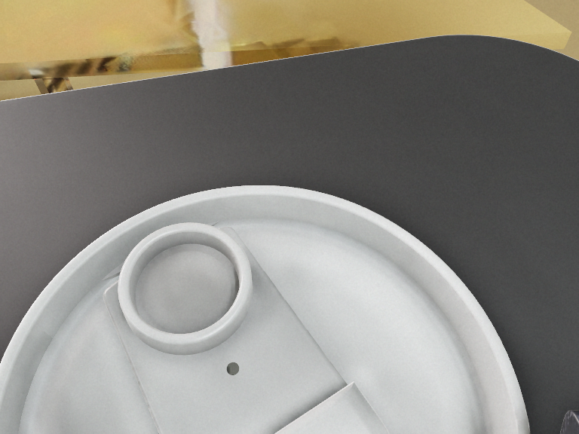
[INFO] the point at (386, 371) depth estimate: 9.8 cm.
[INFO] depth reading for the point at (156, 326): 9.6 cm.
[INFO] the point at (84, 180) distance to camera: 13.8 cm.
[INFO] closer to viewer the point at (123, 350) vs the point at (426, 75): The point at (123, 350).
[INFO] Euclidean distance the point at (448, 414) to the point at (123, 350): 5.9 cm.
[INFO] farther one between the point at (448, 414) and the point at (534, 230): The point at (534, 230).
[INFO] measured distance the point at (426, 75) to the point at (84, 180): 10.1 cm.
